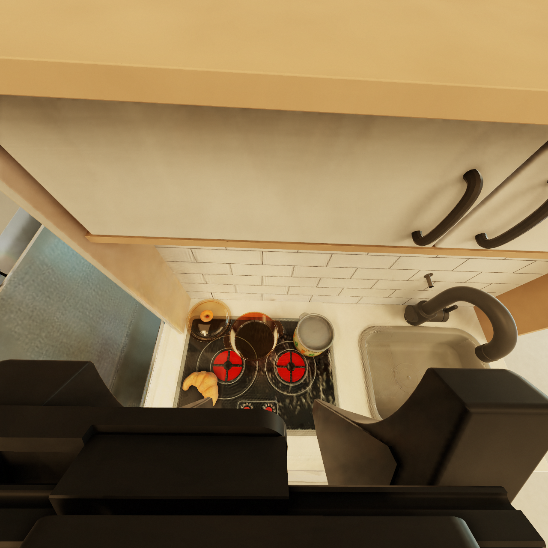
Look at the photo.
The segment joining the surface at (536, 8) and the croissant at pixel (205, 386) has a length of 18.3 inches.
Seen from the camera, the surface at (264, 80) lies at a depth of 2.5 inches.
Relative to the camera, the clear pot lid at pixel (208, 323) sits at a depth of 17.5 inches.
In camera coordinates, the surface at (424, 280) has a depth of 15.8 inches.
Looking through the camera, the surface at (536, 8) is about 3.8 inches away.
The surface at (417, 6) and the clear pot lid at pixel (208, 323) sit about 17.3 inches from each other.
